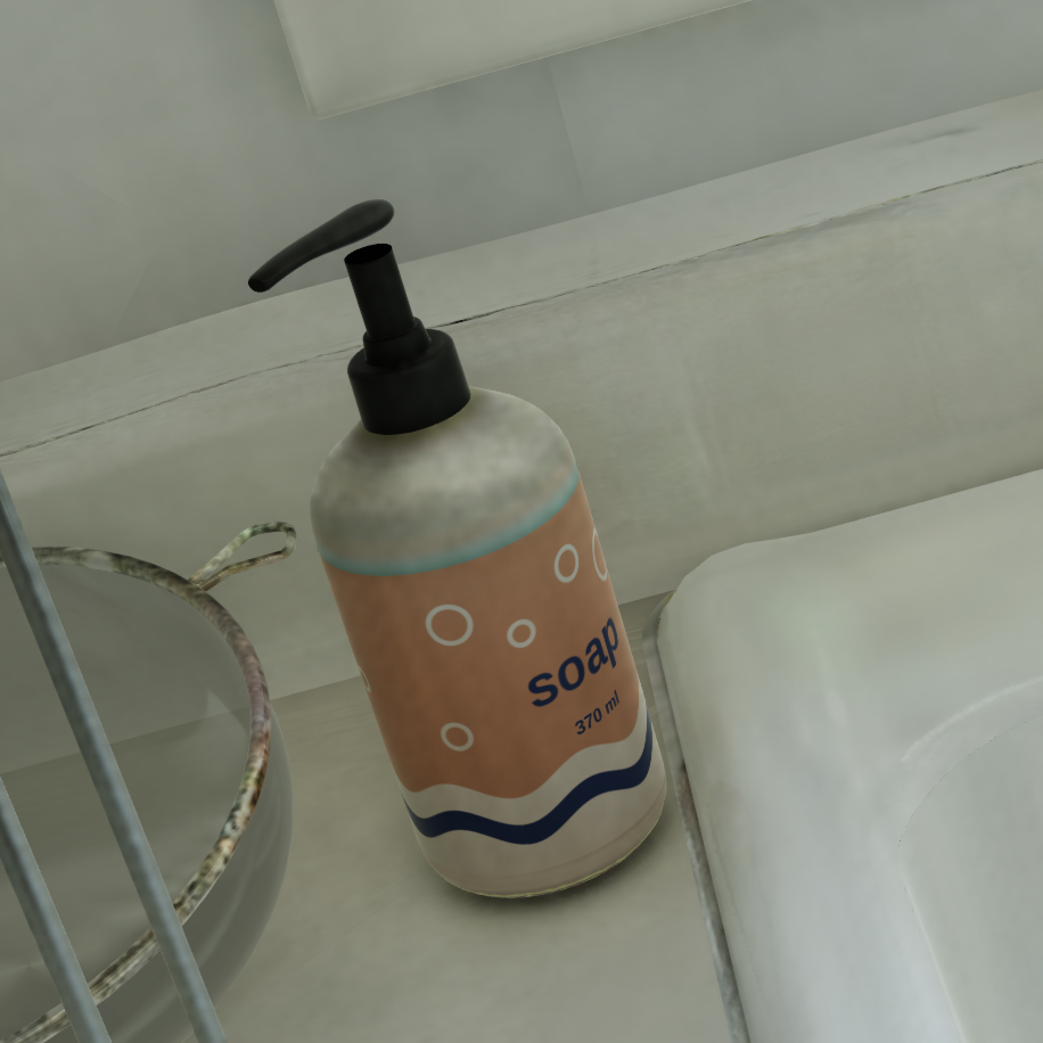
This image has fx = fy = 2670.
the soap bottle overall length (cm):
16.9
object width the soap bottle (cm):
6.6
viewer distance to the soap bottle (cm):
63.2
